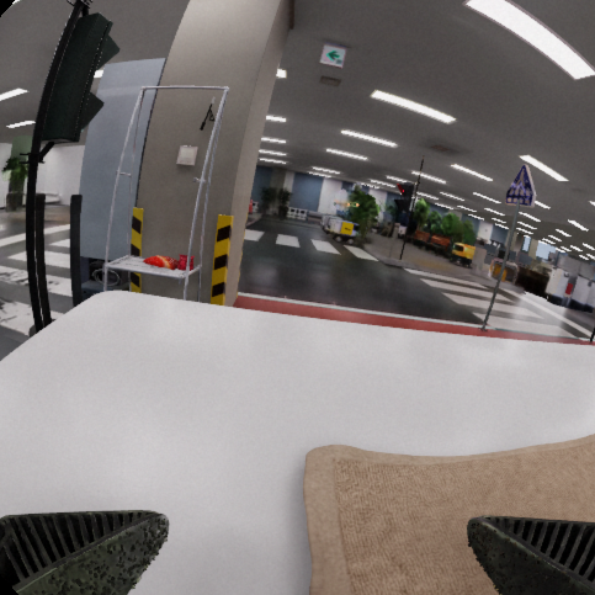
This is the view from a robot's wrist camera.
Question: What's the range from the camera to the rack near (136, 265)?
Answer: 62.9 inches.

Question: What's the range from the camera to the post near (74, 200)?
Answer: 49.2 inches.

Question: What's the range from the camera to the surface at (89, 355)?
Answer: 8.8 inches.

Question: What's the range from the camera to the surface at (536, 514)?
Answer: 4.1 inches.

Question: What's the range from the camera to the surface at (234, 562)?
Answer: 3.8 inches.

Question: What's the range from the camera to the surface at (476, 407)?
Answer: 9.4 inches.

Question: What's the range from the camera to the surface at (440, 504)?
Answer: It's 5.0 inches away.

